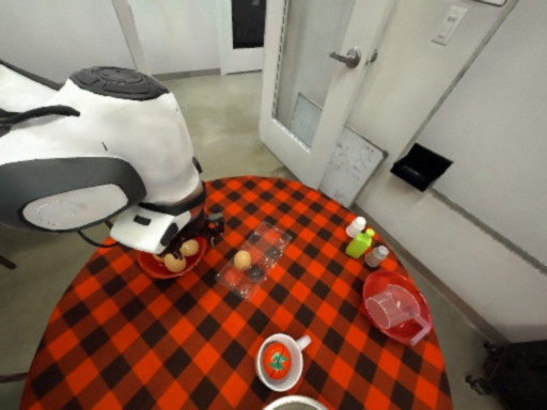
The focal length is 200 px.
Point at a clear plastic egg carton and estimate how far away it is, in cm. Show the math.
Position in the image: (246, 285)
Edges: (231, 291), (274, 226)
Span in pixels = sqrt((274 - 231)^2 + (291 - 226)^2) = 78 px
Actual span ≈ 21.7 cm
Distance from the camera = focal length * actual span / span in pixels = 200 * 21.7 / 78 = 55.6 cm
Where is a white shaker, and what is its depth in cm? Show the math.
Position in the image: (354, 232)
Edges: (349, 235), (364, 217)
Span in pixels = sqrt((364 - 349)^2 + (235 - 217)^2) = 23 px
Actual span ≈ 7.7 cm
Distance from the camera = focal length * actual span / span in pixels = 200 * 7.7 / 23 = 67.0 cm
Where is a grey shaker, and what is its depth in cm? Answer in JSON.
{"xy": [376, 259], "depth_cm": 57.9}
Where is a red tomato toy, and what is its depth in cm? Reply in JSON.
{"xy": [269, 357], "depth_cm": 40.1}
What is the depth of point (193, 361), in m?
0.424
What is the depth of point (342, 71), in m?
1.135
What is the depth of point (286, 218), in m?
0.684
